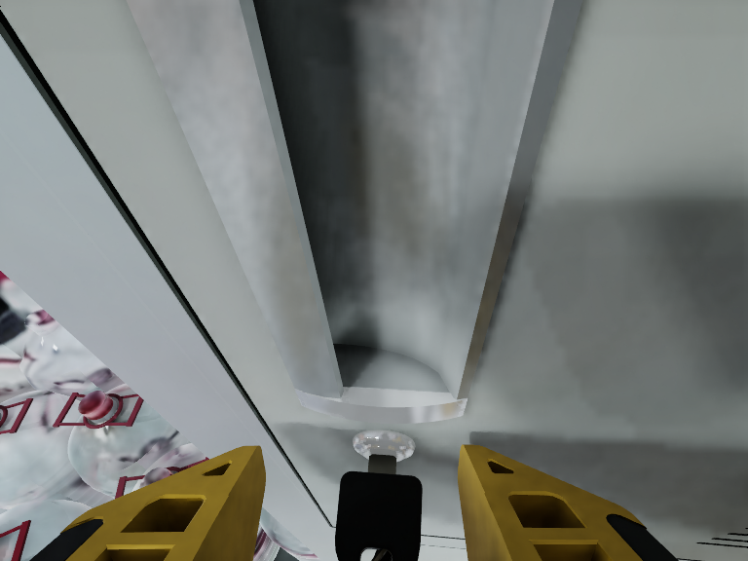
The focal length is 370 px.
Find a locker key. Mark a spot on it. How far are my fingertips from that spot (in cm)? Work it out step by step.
Where the fingertips would meet: at (361, 455), depth: about 9.7 cm
Locker key: at (389, 507), depth: about 9.9 cm
Ahead = object depth - fingertip depth = 9.9 - 9.7 = 0.2 cm
Right of the fingertips: about 0.7 cm
Down from the fingertips: about 1.5 cm
Total distance = sqrt(ahead^2 + right^2 + down^2) = sqrt(0.2^2 + 0.7^2 + 1.5^2) = 1.7 cm
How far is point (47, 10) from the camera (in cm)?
3.7
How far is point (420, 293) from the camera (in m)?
0.07
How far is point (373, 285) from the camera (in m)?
0.08
